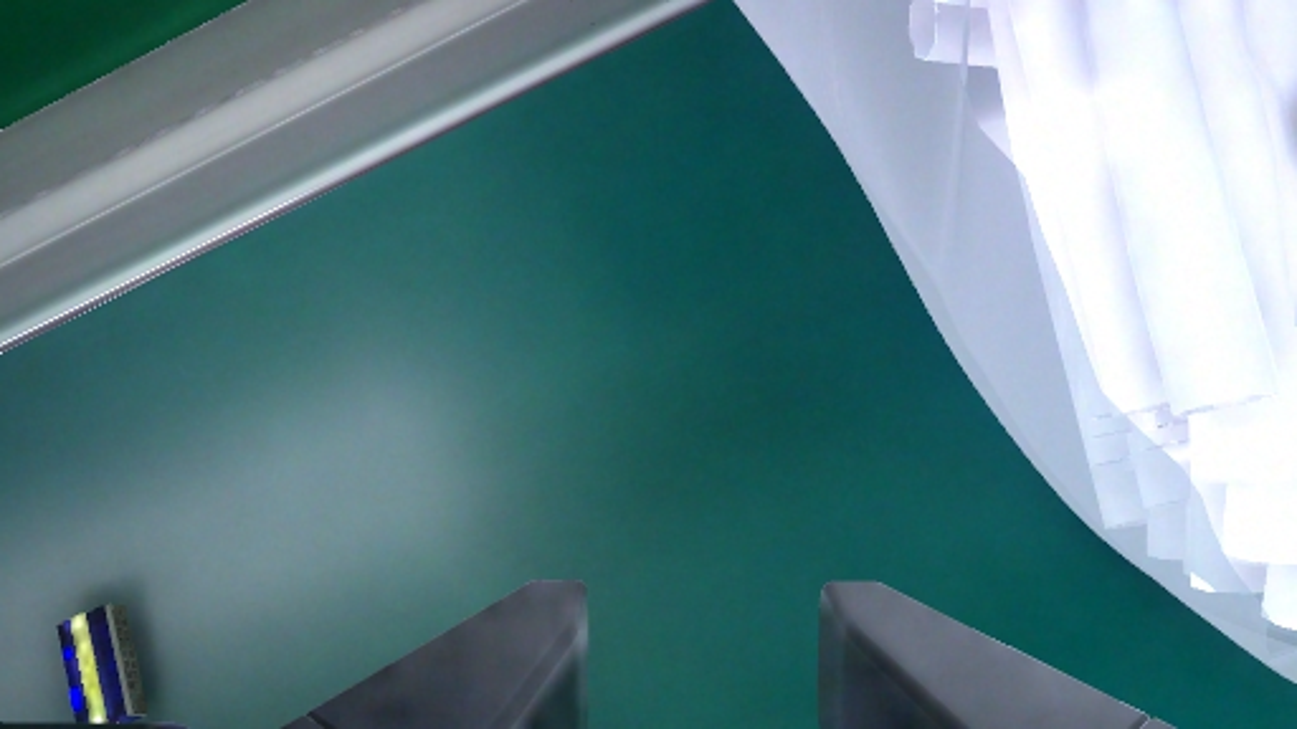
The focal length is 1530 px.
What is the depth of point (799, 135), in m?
0.27
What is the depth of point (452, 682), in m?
0.08
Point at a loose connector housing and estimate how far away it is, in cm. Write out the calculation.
Pixel: (97, 674)
Endpoints: (66, 672), (136, 658)
Apparent span = sqrt((136 - 66)^2 + (672 - 658)^2) = 71 px
Actual span: about 1.3 cm
Distance from the camera = focal length * actual span / apparent span = 1530 * 1.3 / 71 = 28.0 cm
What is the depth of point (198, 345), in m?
0.30
